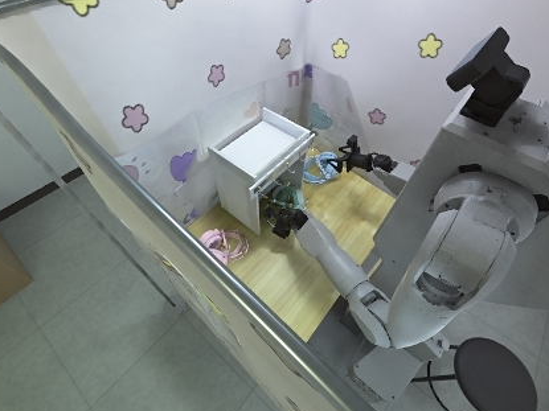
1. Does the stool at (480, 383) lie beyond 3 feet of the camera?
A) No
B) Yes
B
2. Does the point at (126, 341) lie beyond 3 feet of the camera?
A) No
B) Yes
B
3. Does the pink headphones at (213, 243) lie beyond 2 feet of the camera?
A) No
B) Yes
B
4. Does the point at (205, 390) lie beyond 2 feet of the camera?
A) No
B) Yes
B
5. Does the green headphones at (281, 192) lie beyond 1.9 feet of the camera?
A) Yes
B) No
A
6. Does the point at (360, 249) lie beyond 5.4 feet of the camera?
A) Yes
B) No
B
